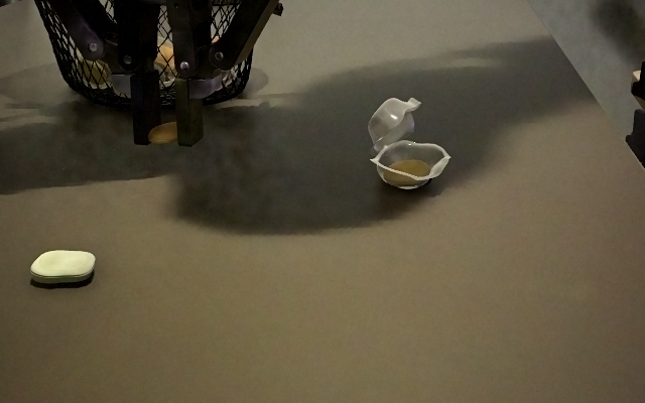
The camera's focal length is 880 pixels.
### Find the depth of the black basket at x=108, y=99. Give it in cm.
60

### How far away does the smooth rounded disc at x=161, y=133 sit from the point where this was shot, in cm?
46

### The point at x=628, y=265: how much farther than the point at x=241, y=331, in cm?
5

### Along the viewing direction, how far away is the point at x=541, y=89, in cm?
64

